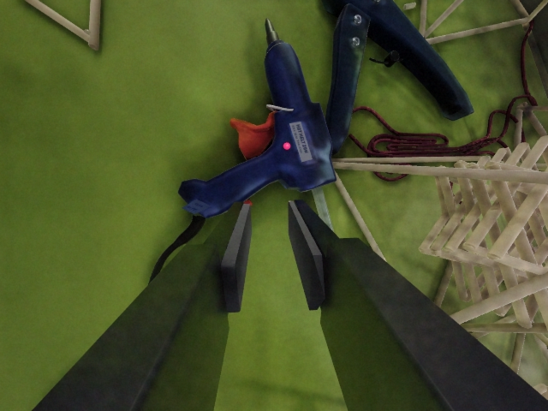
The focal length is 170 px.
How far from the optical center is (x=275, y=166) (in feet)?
0.394

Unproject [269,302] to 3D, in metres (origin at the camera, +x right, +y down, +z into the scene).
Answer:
(-0.004, 0.078, 0.139)

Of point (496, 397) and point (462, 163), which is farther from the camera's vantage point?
point (462, 163)

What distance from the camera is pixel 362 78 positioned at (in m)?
0.164

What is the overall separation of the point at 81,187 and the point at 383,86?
26.0 cm

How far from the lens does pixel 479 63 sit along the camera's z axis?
0.197 metres

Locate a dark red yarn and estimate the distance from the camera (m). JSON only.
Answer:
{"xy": [354, 139], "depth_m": 0.153}

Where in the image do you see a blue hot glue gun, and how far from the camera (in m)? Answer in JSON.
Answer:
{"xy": [296, 124], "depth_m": 0.120}

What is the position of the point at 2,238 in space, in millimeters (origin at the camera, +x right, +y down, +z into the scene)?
(-159, 19, 101)

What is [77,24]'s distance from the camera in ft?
0.382

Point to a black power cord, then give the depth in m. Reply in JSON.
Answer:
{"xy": [195, 225], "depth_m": 0.114}

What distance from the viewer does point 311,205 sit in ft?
0.489

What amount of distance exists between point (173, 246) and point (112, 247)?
0.042 m

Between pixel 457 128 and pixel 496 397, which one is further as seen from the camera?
pixel 457 128

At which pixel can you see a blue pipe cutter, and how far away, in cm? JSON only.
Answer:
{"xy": [388, 17], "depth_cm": 15.1}

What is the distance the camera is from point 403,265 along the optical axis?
16.8 cm

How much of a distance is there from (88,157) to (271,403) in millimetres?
226

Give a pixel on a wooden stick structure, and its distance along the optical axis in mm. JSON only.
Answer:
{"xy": [532, 184], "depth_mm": 107}

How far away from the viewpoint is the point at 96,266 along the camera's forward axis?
112 millimetres

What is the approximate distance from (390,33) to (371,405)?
239mm

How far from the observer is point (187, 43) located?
13.1 centimetres

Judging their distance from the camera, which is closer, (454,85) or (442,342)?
(442,342)
